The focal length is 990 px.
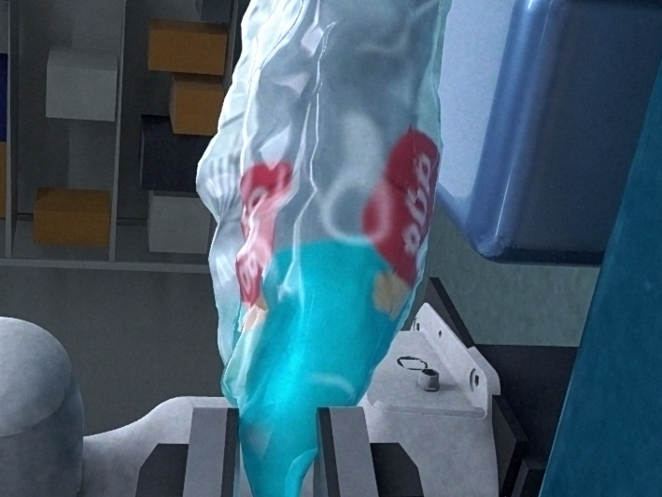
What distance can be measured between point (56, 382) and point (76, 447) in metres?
0.054

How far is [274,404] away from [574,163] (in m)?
0.550

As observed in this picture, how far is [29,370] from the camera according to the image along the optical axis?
568 mm

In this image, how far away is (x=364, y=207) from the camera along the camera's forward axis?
17.0cm

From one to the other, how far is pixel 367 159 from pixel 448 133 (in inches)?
22.82

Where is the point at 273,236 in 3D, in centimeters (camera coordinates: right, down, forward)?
(-1.0, -0.2, 17.2)

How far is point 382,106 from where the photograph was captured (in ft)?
0.580

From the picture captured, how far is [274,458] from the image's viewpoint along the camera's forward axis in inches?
5.65

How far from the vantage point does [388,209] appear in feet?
0.569

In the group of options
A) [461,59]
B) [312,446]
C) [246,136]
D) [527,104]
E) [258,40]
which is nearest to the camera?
[312,446]

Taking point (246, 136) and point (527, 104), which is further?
point (527, 104)

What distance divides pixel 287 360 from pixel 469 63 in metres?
0.583

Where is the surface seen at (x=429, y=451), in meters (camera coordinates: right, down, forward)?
(0.066, 0.136, 0.667)

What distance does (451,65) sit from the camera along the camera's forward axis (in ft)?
2.436

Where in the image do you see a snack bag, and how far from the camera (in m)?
(338, 294), 0.162 m

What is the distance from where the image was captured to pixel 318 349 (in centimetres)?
15.6

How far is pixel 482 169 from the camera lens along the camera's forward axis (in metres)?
0.680

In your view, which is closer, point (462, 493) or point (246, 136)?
point (246, 136)
